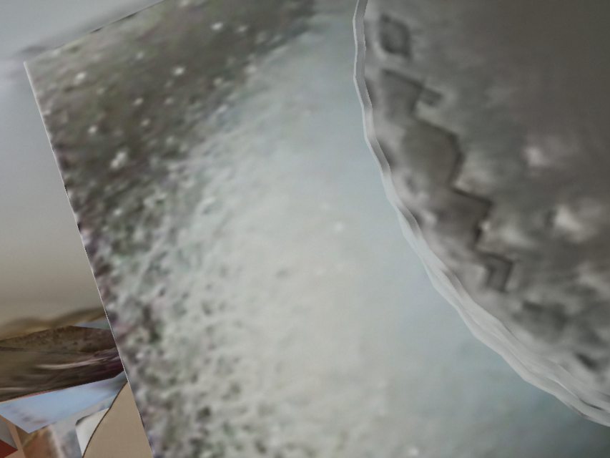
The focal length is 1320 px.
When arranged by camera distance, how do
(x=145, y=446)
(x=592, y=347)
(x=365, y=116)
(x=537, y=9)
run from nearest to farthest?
(x=592, y=347) → (x=365, y=116) → (x=537, y=9) → (x=145, y=446)

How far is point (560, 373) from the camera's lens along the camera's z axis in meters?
0.307

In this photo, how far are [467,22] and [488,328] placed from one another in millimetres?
88

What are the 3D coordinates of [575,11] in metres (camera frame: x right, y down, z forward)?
(0.075, -0.060, 0.366)

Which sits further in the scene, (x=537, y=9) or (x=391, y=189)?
(x=537, y=9)

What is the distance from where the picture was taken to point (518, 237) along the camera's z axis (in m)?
0.333

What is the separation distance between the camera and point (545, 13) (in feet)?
1.197

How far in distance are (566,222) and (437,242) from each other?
37mm

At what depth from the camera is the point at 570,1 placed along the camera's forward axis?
0.367 m

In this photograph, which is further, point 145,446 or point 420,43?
point 145,446

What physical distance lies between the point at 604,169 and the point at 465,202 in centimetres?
4.2

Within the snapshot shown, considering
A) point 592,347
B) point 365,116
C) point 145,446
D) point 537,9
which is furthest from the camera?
point 145,446

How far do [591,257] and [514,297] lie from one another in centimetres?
2.6

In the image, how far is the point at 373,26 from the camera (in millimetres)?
349

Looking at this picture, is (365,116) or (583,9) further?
(583,9)

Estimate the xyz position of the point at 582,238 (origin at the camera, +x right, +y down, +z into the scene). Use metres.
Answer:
(0.070, 0.002, 0.336)

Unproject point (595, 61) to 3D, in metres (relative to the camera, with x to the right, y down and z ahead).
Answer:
(0.079, -0.045, 0.362)

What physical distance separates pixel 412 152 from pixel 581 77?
0.057 metres

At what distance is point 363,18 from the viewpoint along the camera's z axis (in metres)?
0.349

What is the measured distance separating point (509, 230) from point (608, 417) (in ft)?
0.172

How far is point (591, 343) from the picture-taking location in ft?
1.035

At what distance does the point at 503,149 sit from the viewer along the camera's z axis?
0.346 m

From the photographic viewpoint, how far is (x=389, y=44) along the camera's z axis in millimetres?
349
